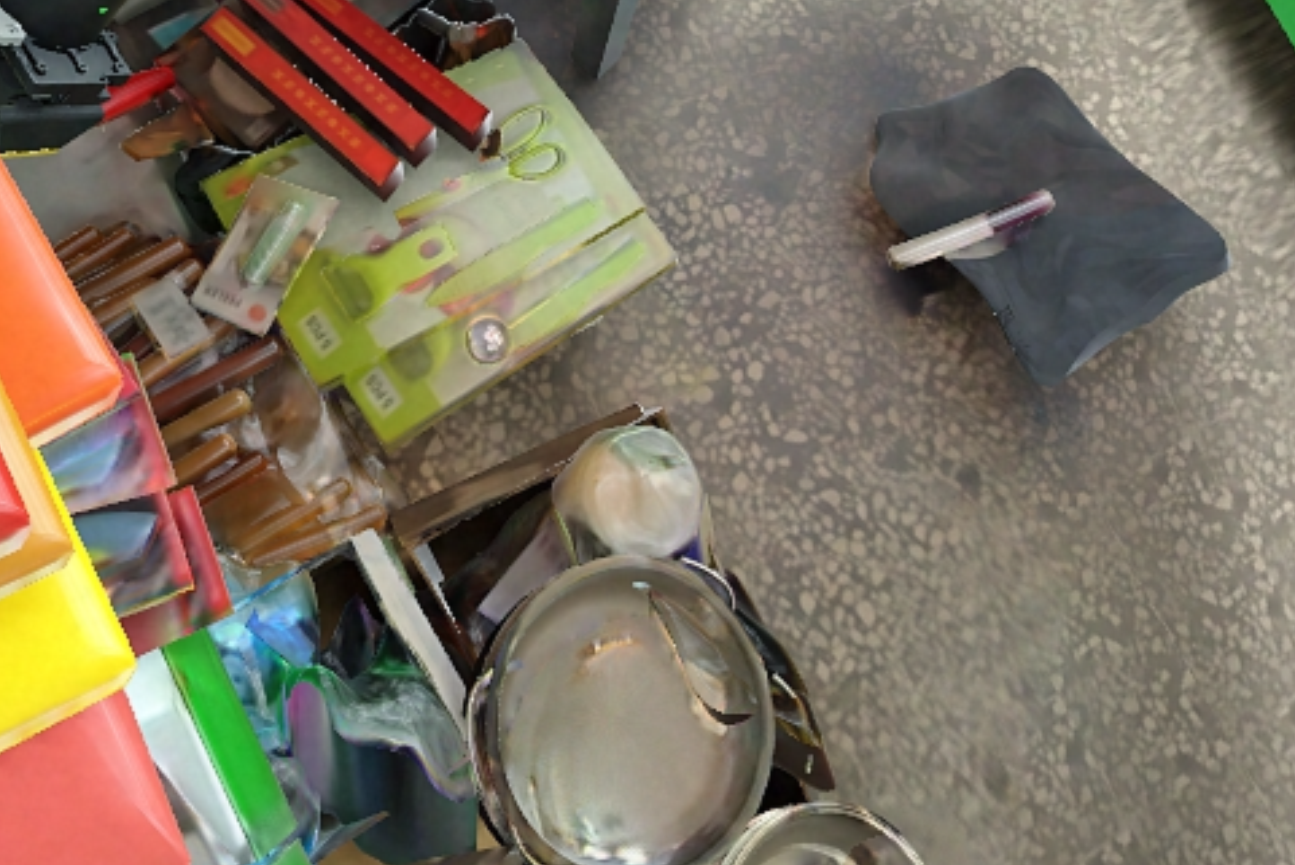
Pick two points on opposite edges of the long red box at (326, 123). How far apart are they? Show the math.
Actual size ≈ 21.3 cm
Endpoints: (208, 19), (398, 187)
Size in the image = sqrt((398 - 208)^2 + (187 - 19)^2) = 254 px
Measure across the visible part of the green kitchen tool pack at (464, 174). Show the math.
Actual size ≈ 28.5 cm
Endpoints: (307, 262), (578, 111)
Size in the image = sqrt((578 - 307)^2 + (262 - 111)^2) = 310 px
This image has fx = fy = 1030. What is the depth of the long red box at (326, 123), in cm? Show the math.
Depth = focal length * actual size / size in the image = 1030 * 21.3 / 254 = 86.4 cm
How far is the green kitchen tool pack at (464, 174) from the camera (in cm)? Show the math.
Depth = focal length * actual size / size in the image = 1030 * 28.5 / 310 = 94.7 cm
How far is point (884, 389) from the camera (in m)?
1.24
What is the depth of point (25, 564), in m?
0.29
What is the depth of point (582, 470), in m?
0.91
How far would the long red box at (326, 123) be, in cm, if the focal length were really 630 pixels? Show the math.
Depth = focal length * actual size / size in the image = 630 * 21.3 / 254 = 52.8 cm
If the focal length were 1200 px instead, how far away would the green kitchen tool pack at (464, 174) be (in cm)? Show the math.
Depth = focal length * actual size / size in the image = 1200 * 28.5 / 310 = 110.3 cm
